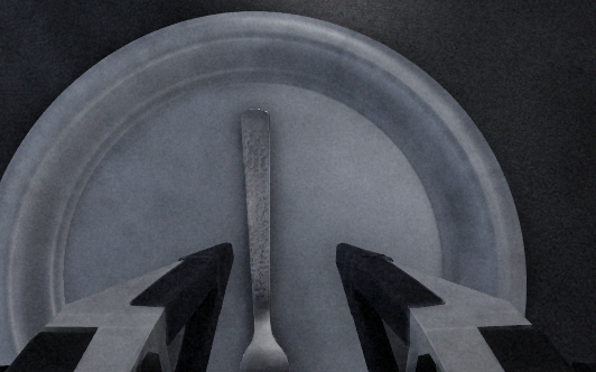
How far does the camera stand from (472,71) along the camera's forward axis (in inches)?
9.17

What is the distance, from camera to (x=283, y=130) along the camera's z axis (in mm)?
217

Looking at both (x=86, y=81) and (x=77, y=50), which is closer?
(x=86, y=81)

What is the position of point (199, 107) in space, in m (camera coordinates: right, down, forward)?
(-0.056, -0.044, 0.219)

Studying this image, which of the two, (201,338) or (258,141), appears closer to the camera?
(201,338)

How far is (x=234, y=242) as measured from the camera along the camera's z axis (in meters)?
0.198

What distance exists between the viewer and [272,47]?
21.6 cm

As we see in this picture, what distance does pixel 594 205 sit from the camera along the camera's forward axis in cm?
21.4

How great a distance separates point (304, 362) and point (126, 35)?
0.692ft

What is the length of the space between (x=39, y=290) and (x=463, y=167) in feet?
0.723

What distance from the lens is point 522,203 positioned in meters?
0.212

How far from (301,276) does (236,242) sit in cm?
3.8

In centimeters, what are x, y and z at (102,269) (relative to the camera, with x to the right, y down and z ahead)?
(-10.1, 4.3, 19.2)

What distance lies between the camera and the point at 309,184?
209mm

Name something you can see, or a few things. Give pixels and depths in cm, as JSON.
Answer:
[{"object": "silver fork", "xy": [255, 149], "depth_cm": 20.8}]

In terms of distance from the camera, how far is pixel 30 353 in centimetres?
7.4

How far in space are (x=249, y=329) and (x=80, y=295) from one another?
0.088 meters

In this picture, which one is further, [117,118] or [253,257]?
[117,118]
